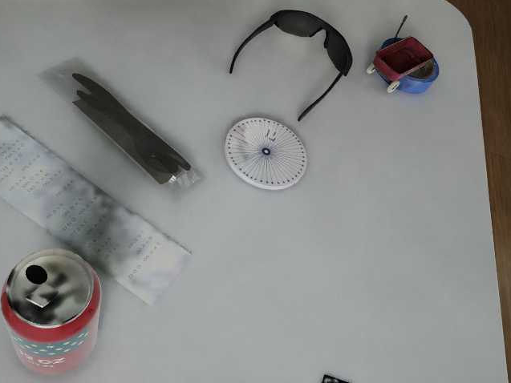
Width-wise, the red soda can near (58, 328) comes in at 64 mm.
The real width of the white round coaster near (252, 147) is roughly 103 mm.
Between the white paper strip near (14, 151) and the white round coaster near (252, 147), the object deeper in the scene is the white round coaster.
